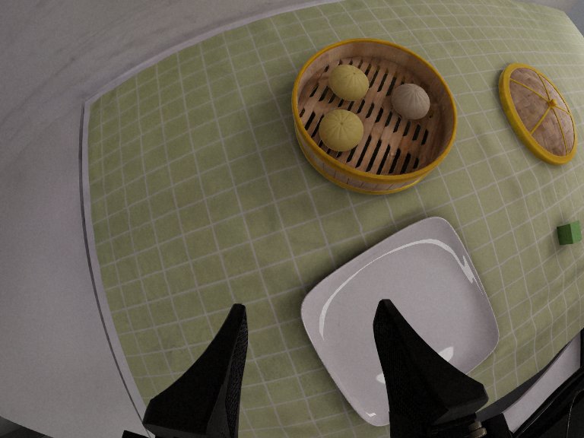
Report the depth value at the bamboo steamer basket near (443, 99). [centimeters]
approximately 31.1 cm
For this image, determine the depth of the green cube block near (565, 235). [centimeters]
approximately 28.7 cm
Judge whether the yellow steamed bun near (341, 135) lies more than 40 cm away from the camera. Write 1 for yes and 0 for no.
0
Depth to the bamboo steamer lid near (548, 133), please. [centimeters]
approximately 30.4 cm
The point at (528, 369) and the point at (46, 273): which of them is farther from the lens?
the point at (46, 273)
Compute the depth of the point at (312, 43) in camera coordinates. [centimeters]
approximately 39.2 cm
